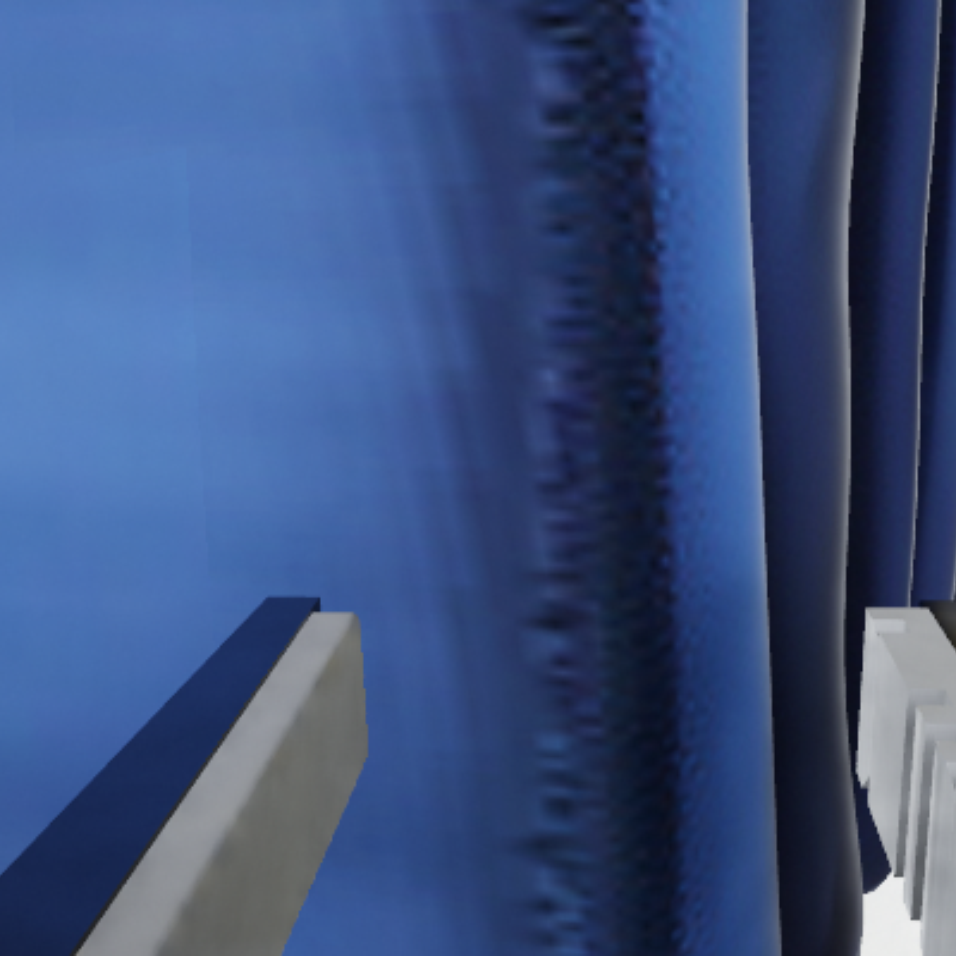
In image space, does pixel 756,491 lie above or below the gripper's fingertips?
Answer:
above
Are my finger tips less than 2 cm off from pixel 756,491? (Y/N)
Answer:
N
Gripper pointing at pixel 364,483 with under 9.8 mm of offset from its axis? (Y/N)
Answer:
N
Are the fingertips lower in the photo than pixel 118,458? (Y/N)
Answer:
Y
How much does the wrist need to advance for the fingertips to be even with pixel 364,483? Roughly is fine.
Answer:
0.03 m
